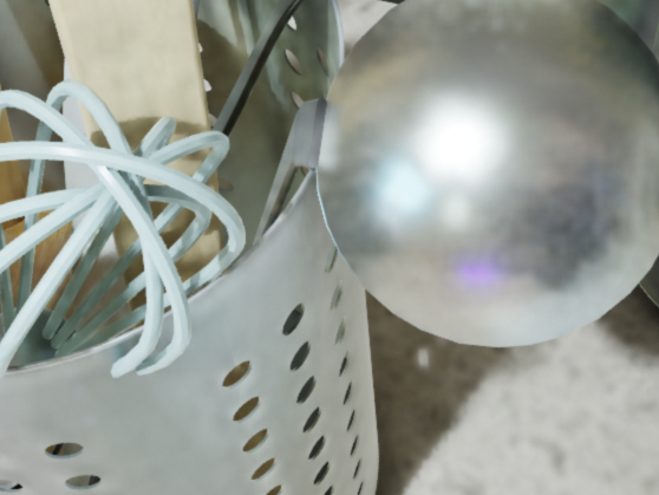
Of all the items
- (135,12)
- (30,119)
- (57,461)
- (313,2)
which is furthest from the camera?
(30,119)

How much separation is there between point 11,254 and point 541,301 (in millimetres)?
79

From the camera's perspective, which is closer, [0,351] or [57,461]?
[0,351]

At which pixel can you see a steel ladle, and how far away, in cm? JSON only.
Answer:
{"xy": [481, 96], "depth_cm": 19.3}

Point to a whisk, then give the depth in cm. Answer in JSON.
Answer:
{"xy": [47, 330], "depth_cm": 26.5}

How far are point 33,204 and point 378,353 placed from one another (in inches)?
9.21

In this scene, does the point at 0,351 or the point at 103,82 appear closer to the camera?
the point at 0,351

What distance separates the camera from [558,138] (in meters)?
0.19

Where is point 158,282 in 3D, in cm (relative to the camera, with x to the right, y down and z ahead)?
(-2.3, 0.5, 17.8)

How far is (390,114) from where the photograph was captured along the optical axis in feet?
0.65

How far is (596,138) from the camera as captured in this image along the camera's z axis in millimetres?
195

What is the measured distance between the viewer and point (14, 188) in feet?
1.03

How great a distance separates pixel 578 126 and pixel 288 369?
0.265 feet

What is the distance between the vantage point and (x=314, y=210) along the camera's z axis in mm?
223

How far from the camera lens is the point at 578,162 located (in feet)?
0.64

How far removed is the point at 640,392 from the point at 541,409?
0.095 feet

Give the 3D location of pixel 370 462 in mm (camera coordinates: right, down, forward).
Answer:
(11, 56, 351)

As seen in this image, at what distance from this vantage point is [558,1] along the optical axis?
203 millimetres

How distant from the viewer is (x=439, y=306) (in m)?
0.20
